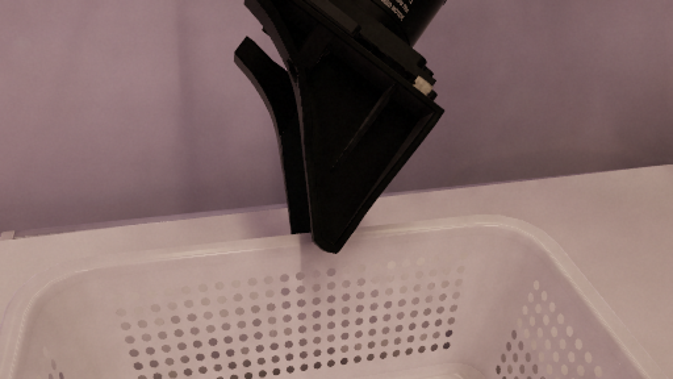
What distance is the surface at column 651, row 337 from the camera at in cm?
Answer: 40.6 centimeters.
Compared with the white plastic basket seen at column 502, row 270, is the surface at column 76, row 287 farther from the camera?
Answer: No.
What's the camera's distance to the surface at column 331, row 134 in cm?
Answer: 29.1 centimeters.
